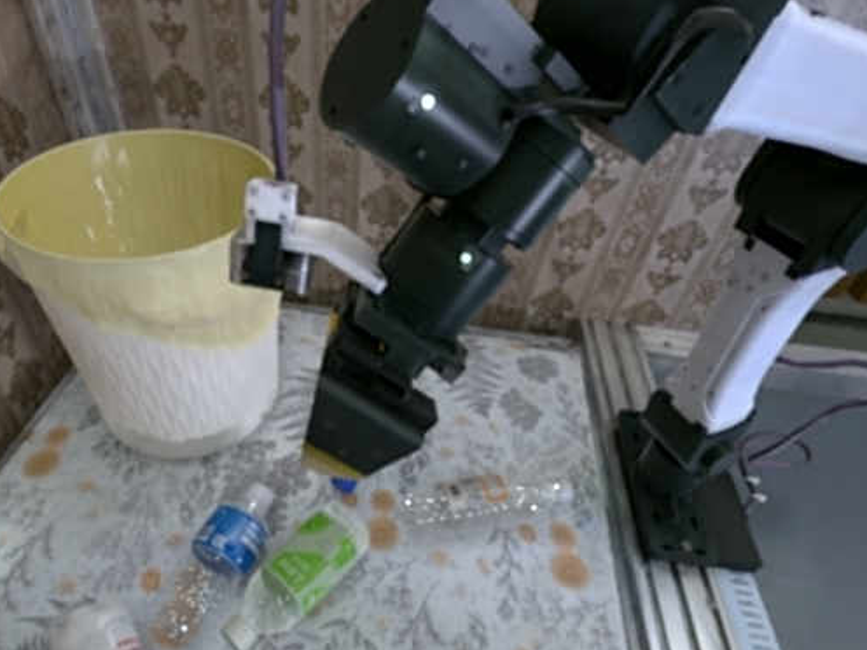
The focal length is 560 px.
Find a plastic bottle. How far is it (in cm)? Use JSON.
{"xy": [198, 601], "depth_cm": 49.9}
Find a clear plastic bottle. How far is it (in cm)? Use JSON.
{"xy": [495, 502], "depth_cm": 58.9}
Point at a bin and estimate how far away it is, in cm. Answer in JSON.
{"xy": [114, 252], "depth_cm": 68.8}
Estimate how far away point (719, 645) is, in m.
0.55
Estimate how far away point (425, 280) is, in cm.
26.5
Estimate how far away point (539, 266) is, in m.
0.85
